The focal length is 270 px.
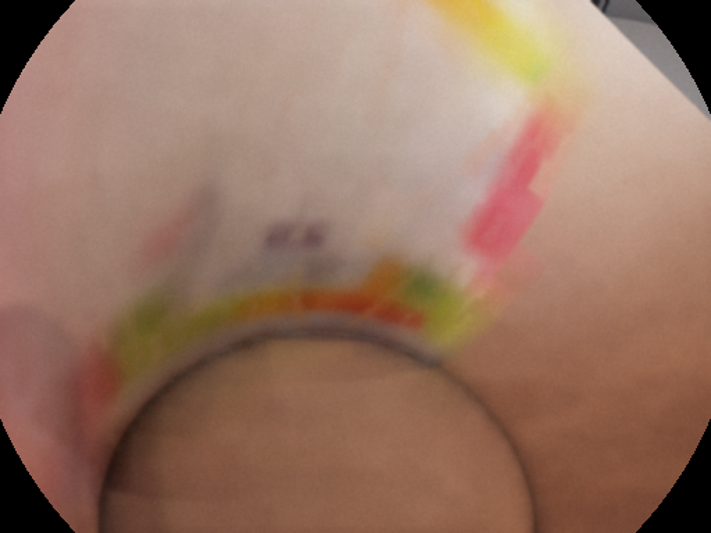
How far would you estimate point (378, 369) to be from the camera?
0.182 metres

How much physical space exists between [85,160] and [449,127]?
14.6 cm

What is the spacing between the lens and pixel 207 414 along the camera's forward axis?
10.8 centimetres

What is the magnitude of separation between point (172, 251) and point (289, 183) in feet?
0.172

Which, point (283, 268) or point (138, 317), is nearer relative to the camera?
point (138, 317)

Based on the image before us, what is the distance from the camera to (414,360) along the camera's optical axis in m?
0.205

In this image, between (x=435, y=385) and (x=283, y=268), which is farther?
(x=435, y=385)

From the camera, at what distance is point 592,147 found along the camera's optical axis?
11.4 centimetres

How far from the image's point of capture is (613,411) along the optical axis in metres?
0.104

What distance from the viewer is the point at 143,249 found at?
0.062 metres

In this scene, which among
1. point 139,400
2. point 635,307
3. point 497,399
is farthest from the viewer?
point 497,399

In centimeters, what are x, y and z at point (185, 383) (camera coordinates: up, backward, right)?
(-6.3, -11.3, -9.2)

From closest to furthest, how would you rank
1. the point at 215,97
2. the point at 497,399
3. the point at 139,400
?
1. the point at 215,97
2. the point at 139,400
3. the point at 497,399

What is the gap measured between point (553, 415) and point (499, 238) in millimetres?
149

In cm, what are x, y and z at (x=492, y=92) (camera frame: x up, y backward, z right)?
(9.5, -11.0, 7.4)

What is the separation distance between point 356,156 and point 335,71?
4.1 centimetres

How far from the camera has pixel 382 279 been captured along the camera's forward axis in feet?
0.564

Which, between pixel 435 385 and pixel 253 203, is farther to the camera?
pixel 435 385

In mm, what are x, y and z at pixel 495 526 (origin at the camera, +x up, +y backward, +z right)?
(-177, -100, 95)

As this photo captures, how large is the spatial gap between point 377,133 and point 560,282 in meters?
0.157

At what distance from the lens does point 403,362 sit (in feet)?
0.648

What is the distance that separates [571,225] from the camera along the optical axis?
13.7cm

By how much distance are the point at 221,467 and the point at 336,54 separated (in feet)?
0.593
